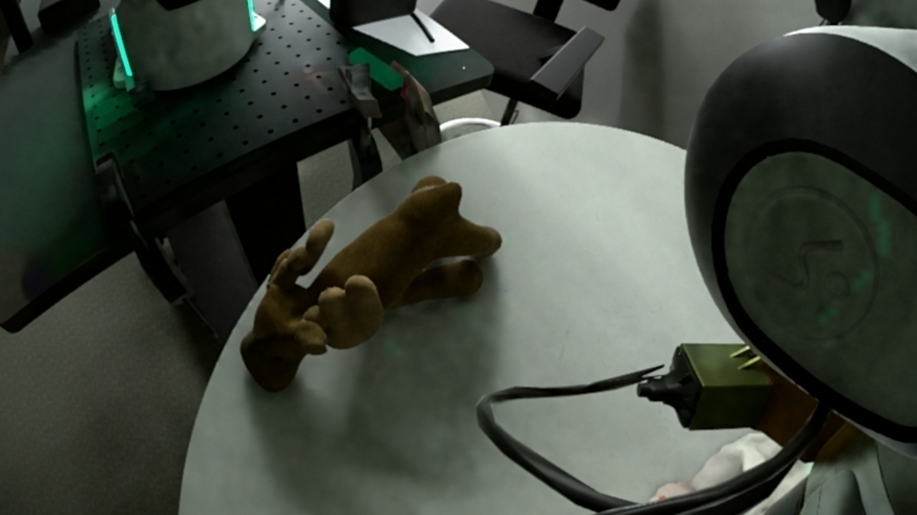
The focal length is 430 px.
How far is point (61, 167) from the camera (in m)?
0.29
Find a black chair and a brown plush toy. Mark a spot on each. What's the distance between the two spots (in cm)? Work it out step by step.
Black chair: pixel (523, 62), depth: about 92.8 cm
Brown plush toy: pixel (334, 321), depth: about 23.3 cm
Offset in the image plane: about 59.3 cm
Depth offset = 92.8 - 23.3 = 69.5 cm
Total distance = sqrt(offset in the image plane^2 + depth offset^2) = sqrt(59.3^2 + 69.5^2) = 91.4 cm
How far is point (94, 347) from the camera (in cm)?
115.4
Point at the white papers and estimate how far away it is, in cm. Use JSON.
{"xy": [403, 27], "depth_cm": 47.9}
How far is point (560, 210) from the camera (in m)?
0.41
